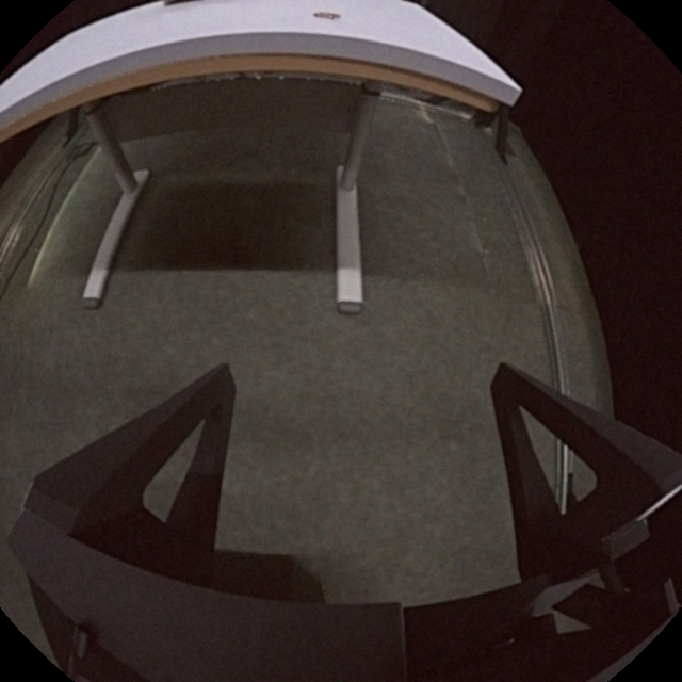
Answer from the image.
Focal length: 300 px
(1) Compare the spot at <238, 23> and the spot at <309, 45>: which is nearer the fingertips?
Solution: The spot at <309, 45>
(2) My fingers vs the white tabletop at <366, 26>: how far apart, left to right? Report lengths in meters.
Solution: Right by 0.013m
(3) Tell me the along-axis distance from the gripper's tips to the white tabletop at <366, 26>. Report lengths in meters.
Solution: 0.230m
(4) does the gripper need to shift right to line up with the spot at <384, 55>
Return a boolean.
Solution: True
